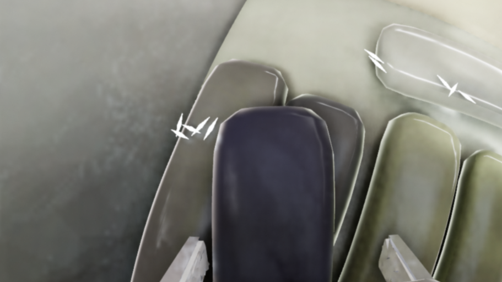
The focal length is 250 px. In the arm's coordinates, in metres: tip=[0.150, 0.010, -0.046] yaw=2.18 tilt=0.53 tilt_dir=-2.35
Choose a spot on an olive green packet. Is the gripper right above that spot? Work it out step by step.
Olive green packet: at (485, 200)
Where the gripper would land: (297, 250)
Offset right in the image ≈ 0.108 m
Offset up in the image ≈ 0.020 m
Image right, in the arm's axes = (cos(yaw), sin(yaw)) = (cos(2.18), sin(2.18)) = (-0.572, 0.820)
Image up, in the arm's axes = (-sin(yaw), cos(yaw)) = (-0.820, -0.572)
Move = offset right × image right + offset up × image up = 0.108 × (-0.572, 0.820) + 0.020 × (-0.820, -0.572) = (-0.078, 0.077) m
Goal = tip + move = (0.150, 0.010) + (-0.078, 0.077) = (0.072, 0.087) m
Length of the move = √((-0.078)² + 0.077²) = 0.110 m
Lined up (within 0.02 m)? 0.110 ≥ 0.02, so no
